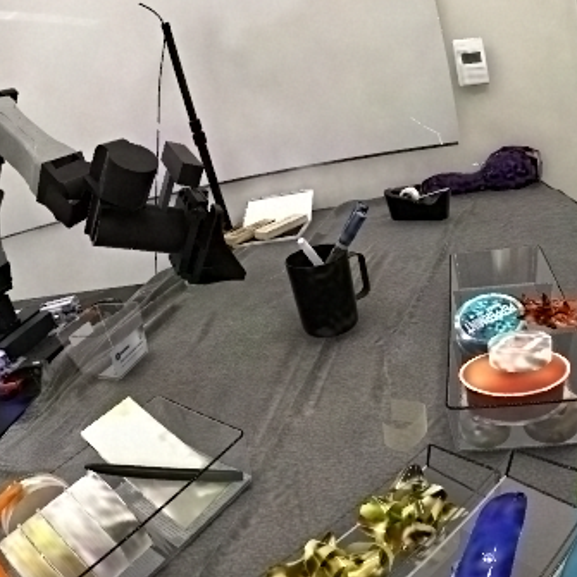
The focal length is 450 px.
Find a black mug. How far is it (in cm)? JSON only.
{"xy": [317, 291], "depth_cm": 55.5}
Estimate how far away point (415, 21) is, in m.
1.033
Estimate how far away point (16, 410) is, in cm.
55.4
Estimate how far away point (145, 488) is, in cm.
33.7
